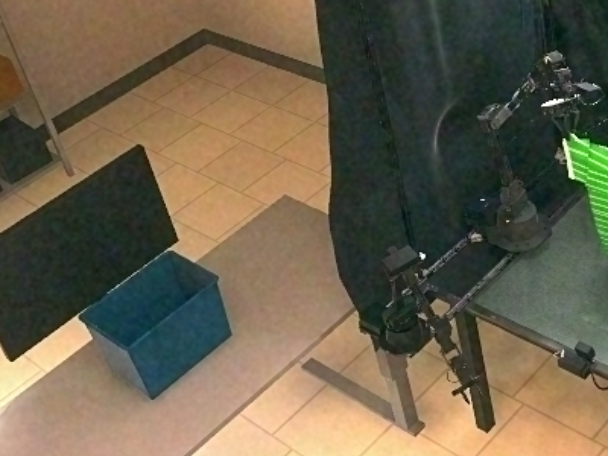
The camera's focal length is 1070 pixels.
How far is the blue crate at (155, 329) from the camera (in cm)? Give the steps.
Actual size ≈ 43.5 cm
Edges: (106, 364), (218, 280)
Apparent size = sqrt((218 - 106)^2 + (364 - 280)^2) = 140 px
Distance from the camera = focal length * actual size / apparent size = 1070 * 43.5 / 140 = 332.5 cm
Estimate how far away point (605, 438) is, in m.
3.682
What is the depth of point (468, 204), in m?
3.497
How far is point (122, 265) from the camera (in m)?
3.323
